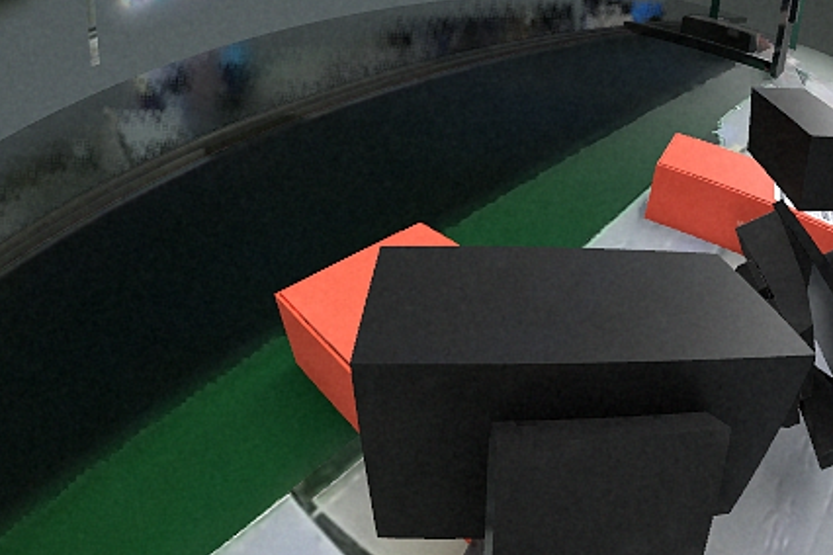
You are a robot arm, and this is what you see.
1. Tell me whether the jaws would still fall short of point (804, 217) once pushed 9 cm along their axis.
Yes
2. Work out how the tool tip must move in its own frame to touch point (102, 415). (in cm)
left by 21.4; up by 1.4; forward by 7.9
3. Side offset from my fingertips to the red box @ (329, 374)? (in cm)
left by 6.2
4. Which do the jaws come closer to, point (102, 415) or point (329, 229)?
point (102, 415)
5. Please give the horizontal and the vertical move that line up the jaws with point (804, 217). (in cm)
right by 24.9; up by 13.7
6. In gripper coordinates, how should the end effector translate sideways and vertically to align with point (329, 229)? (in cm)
left by 10.0; up by 12.2
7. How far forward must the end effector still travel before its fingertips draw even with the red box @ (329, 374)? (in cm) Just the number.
5.7
